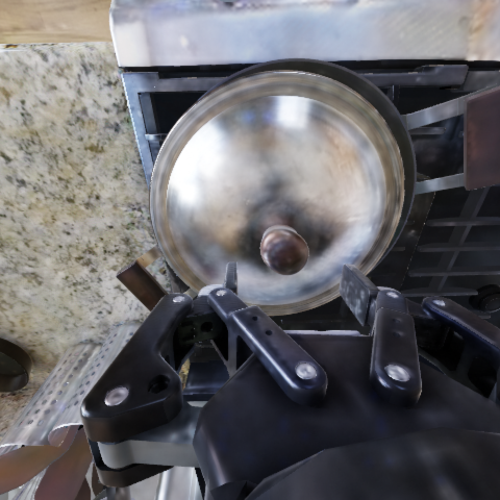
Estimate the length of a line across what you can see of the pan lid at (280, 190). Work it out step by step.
Actual size ≈ 25.9 cm
Endpoints: (158, 152), (396, 227)
Size in pixels = √((396 - 158)² + (227 - 152)²) = 250 px
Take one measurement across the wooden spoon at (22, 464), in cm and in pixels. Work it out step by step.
Actual size ≈ 4.2 cm
Endpoints: (16, 449), (29, 480)
Size in pixels = √((29 - 16)² + (480 - 449)²) = 34 px
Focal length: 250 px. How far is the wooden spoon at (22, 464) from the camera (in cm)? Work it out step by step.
Distance = focal length · actual size / size in pixels = 250 · 4.2 / 34 = 30.9 cm
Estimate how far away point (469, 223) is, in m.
0.347
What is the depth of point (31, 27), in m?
0.952
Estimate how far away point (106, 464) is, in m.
0.063
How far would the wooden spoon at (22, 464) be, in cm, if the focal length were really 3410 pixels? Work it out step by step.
Distance = focal length · actual size / size in pixels = 3410 · 4.2 / 34 = 421.2 cm
